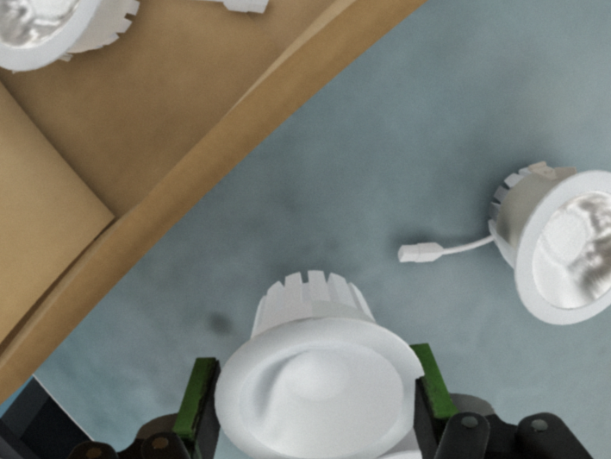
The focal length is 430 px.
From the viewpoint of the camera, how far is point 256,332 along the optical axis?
0.143 m

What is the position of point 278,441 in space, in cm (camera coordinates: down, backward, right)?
(7.3, -13.6, -0.9)

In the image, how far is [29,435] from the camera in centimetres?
32.2

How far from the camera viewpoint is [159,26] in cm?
16.4

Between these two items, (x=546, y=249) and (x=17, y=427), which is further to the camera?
(x=17, y=427)

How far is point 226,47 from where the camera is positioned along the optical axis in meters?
0.167

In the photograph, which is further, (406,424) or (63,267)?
(63,267)

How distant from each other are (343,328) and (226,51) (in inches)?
4.79

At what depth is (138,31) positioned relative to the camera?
164mm

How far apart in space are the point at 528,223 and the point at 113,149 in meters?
0.177

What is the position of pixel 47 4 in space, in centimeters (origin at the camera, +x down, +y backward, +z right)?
(-8.5, -12.8, -9.9)

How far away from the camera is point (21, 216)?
145 mm

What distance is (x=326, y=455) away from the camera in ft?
0.447

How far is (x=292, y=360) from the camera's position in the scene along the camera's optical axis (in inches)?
5.48

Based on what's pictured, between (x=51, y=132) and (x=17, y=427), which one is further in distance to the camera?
(x=17, y=427)

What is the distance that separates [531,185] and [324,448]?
131 millimetres
